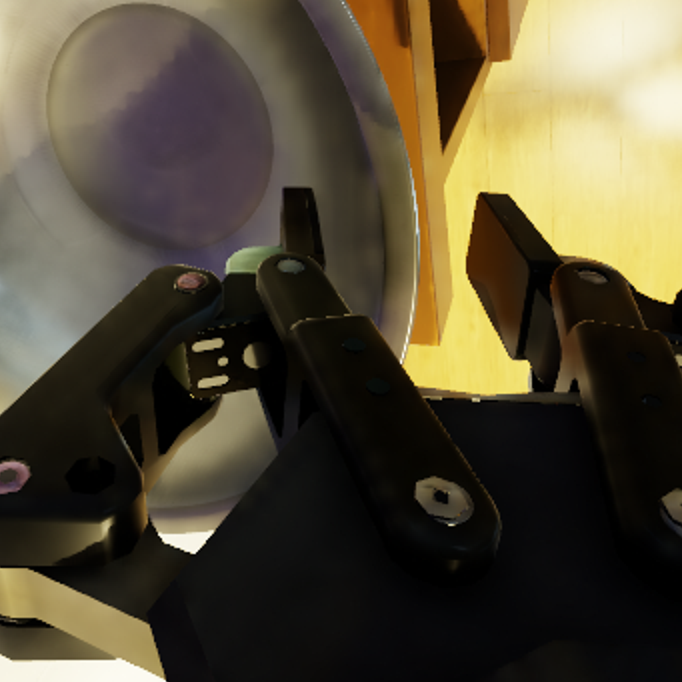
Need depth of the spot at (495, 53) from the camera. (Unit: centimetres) roughly 55 cm
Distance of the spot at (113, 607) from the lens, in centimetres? roughly 8 cm
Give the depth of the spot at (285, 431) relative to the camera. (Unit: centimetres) roughly 12 cm
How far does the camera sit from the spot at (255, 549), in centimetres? roughly 8 cm
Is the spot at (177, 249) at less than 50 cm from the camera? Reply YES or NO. YES
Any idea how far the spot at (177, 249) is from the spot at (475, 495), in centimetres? roughly 18 cm
